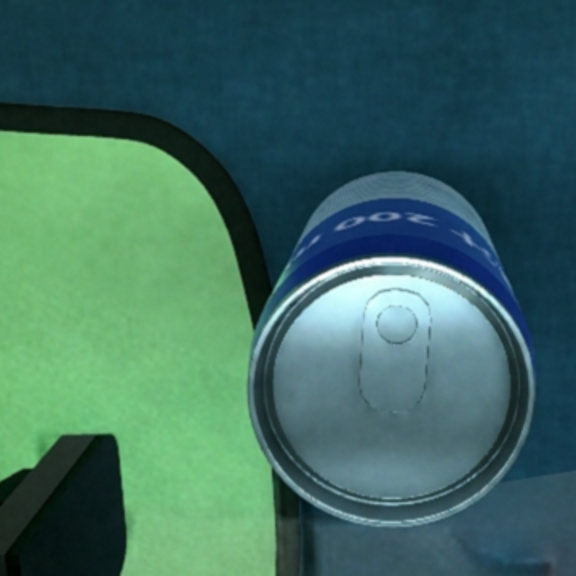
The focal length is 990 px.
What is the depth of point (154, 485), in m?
0.29
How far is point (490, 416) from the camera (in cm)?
17.9
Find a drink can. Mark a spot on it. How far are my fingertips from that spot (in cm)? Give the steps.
Where the fingertips would meet: pixel (408, 471), depth ~ 15.3 cm
Drink can: pixel (365, 296), depth ~ 17.4 cm
Ahead = object depth - fingertip depth = 17.4 - 15.3 = 2.1 cm
Right of the fingertips ~ -0.8 cm
Down from the fingertips ~ -2.7 cm
Total distance = sqrt(ahead**2 + right**2 + down**2) = sqrt(2.1**2 + (-0.8)**2 + (-2.7)**2) = 3.5 cm
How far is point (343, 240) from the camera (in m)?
0.18
